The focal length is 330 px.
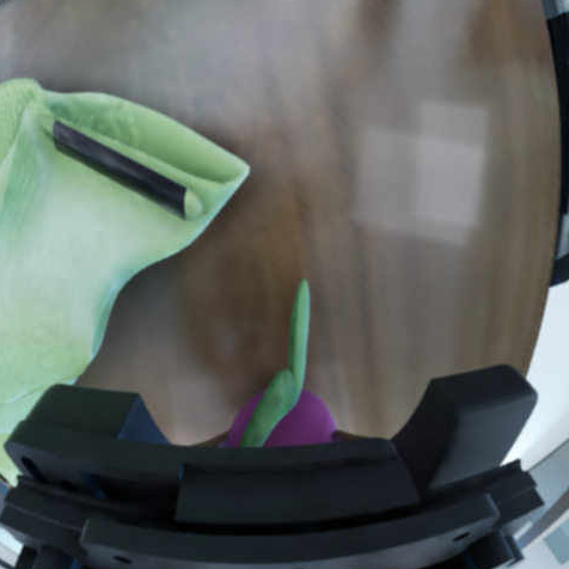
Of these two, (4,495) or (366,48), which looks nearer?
(366,48)

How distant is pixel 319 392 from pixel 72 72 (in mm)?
177

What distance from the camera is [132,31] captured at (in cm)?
8.0

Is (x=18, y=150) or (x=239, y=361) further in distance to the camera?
(x=239, y=361)

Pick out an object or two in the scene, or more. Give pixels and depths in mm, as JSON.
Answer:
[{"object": "purple toy vegetable", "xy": [251, 427], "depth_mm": 90}, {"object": "green cloth", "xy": [4, 242], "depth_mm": 66}]

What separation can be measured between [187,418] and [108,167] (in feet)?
0.42

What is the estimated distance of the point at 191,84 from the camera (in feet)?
0.30

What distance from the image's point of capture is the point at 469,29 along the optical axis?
0.315 ft

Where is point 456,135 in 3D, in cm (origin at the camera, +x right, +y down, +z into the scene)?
(7.4, -6.2, 11.7)

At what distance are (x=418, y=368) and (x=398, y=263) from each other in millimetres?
70

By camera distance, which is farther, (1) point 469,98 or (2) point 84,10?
(1) point 469,98

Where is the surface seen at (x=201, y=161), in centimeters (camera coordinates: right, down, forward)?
(-2.6, -3.8, 9.5)

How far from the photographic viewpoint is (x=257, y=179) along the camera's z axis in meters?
0.11

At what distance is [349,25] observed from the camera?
0.300 feet

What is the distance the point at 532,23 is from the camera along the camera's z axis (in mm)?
96

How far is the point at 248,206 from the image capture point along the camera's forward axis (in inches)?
4.54

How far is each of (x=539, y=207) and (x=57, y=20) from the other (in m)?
0.24

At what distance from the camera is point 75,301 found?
0.249 ft
